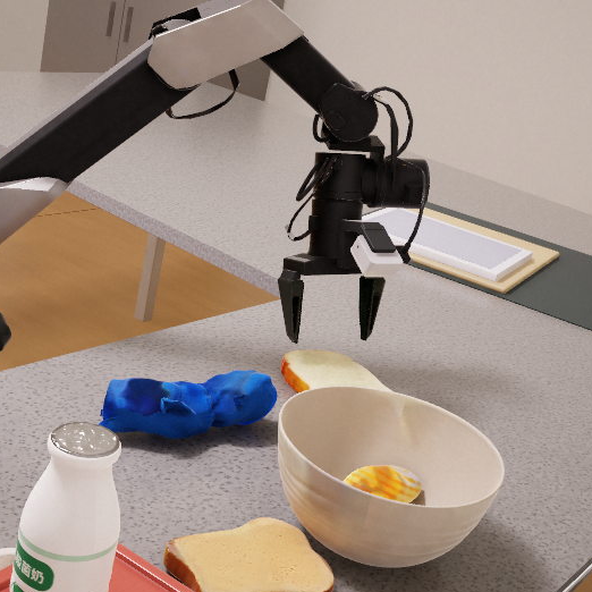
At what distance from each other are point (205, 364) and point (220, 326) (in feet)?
0.39

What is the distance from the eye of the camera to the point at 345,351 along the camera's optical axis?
127.8cm

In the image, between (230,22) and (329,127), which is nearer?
(230,22)

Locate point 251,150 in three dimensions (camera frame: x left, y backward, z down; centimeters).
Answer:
(9.5, -220.5, -31.0)

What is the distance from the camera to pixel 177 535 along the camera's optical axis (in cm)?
84.2

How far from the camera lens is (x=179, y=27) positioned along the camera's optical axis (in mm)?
1023

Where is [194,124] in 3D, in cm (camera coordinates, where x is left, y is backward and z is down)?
(22.9, -233.3, -38.7)

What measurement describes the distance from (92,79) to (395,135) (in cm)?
162.4

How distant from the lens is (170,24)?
3.475ft

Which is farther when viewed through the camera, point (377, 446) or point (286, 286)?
point (286, 286)

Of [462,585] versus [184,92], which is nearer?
[462,585]

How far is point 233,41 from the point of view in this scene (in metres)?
1.03

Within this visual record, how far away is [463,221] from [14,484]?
4.132 feet

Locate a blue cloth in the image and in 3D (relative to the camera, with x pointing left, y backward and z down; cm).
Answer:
(203, 407), at (8.7, -98.2, 10.5)

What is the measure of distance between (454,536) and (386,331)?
1.866 feet

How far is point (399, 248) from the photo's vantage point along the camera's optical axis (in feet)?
3.66

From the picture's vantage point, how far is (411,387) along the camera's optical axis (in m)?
1.22

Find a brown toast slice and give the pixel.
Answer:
[268,549]

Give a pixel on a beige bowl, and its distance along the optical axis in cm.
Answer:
(366, 525), 79.3 cm

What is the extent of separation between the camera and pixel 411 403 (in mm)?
957
